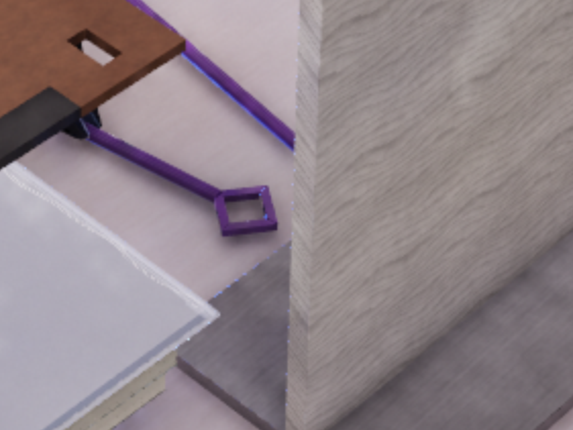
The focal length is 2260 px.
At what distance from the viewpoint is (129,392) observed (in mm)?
968

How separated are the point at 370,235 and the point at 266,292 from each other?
0.461 feet

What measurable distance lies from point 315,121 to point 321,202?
48mm

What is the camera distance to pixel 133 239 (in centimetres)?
114.5

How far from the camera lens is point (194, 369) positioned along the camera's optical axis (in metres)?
1.072

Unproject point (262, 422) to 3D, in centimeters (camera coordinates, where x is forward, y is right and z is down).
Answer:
(105.2, -1.1, 9.7)

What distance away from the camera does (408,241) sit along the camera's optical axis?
3.309 ft

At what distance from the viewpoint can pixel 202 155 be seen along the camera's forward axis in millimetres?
1190

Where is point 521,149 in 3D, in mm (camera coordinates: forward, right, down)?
(1047, 108, -30)

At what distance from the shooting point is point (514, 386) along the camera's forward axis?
1068mm

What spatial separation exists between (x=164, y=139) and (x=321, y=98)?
1.056 ft

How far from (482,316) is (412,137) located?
166 millimetres

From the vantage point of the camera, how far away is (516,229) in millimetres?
1089

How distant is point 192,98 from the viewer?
1.222 m
